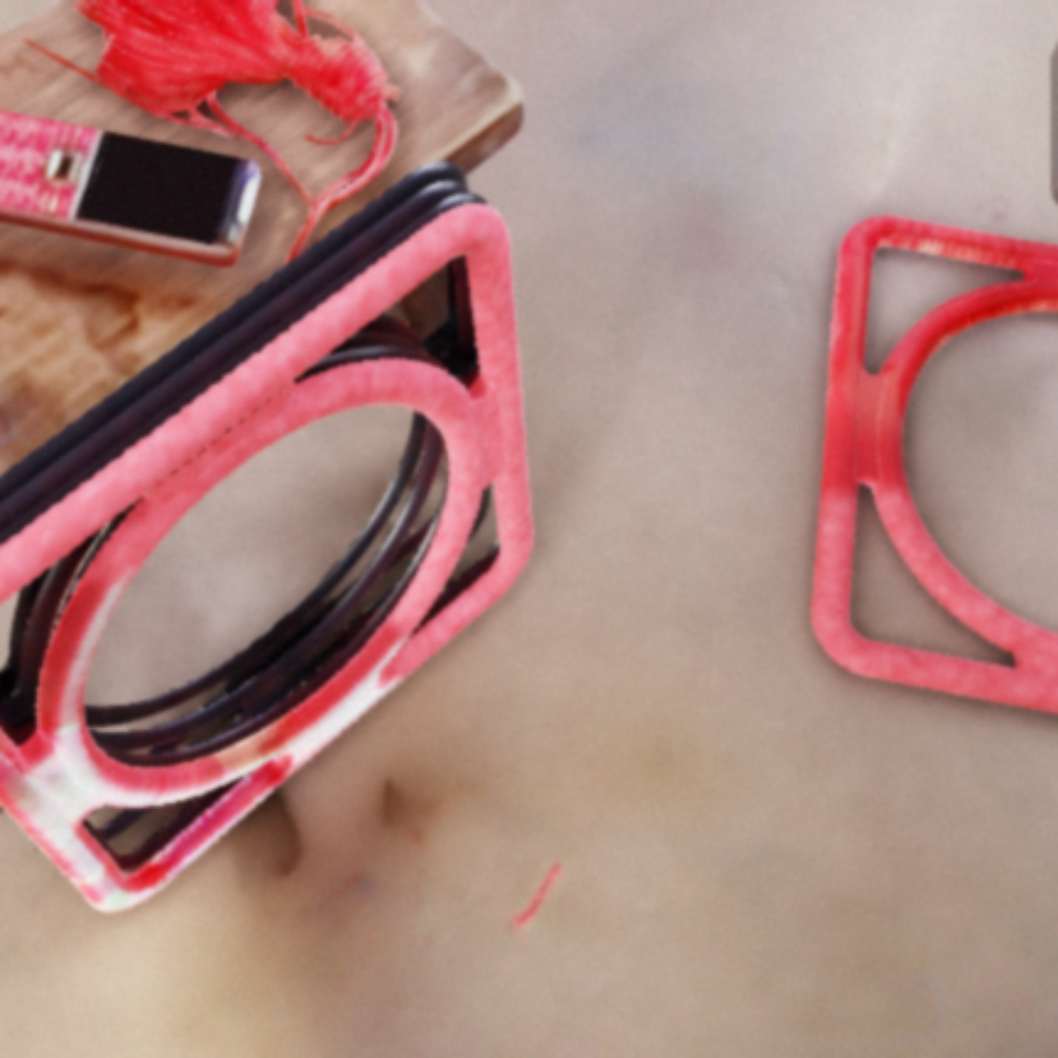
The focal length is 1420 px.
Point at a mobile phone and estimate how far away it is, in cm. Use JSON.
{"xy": [62, 167], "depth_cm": 60.6}
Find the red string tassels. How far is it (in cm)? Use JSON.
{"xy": [214, 45], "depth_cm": 63.6}
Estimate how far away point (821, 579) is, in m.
0.88
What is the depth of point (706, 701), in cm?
86.5
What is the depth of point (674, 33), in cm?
104.7
